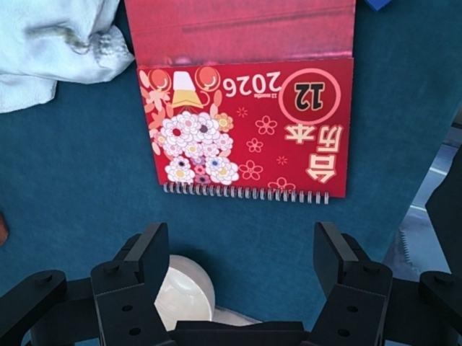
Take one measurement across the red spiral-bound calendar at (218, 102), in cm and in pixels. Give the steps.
Physical span: about 21.6 cm
Endpoints: (142, 102), (350, 102)
Span in the image = 350 - 142 = 208 px
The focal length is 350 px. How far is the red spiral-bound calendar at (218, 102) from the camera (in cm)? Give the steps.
Distance from the camera = focal length * physical span / span in the image = 350 * 21.6 / 208 = 36.3 cm
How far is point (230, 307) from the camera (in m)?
0.476
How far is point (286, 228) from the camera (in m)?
0.406
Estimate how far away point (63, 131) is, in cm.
45.9
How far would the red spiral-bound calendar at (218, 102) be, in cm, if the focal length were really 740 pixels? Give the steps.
Distance from the camera = focal length * physical span / span in the image = 740 * 21.6 / 208 = 76.8 cm
